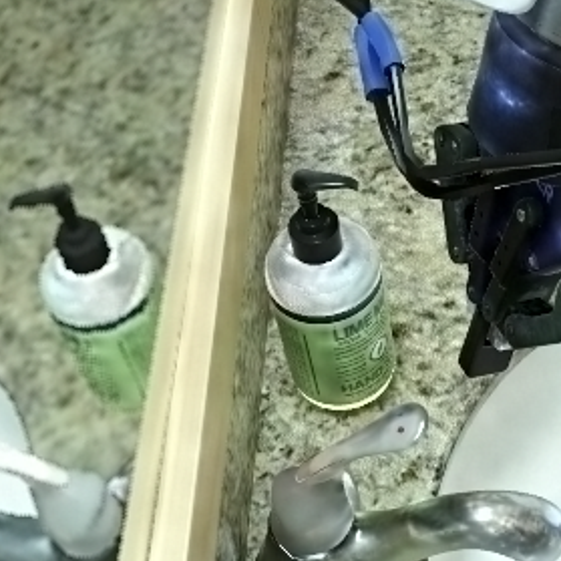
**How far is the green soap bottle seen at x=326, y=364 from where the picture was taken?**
Around 0.752 m.

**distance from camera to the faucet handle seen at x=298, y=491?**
Around 0.648 m.

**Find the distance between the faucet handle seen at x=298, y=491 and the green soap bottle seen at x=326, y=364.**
Around 0.121 m.

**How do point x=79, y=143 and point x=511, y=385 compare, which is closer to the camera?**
Point x=79, y=143.

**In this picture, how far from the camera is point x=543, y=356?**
Around 0.866 m.

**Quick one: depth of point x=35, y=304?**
Around 0.470 m.

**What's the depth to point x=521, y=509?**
Around 0.650 m.

